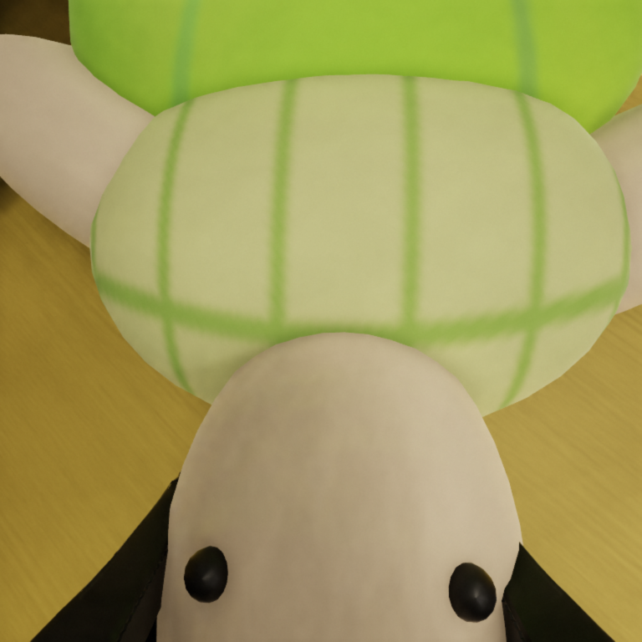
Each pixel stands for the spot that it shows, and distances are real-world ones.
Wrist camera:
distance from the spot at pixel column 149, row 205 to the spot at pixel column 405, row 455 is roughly 2.7 inches
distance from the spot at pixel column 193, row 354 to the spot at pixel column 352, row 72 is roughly 2.6 inches
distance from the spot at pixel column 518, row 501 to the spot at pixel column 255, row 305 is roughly 6.3 inches
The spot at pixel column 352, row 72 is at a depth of 3.5 inches.
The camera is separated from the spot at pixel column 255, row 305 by 3.2 inches.
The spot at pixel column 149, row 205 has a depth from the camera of 3.5 inches.
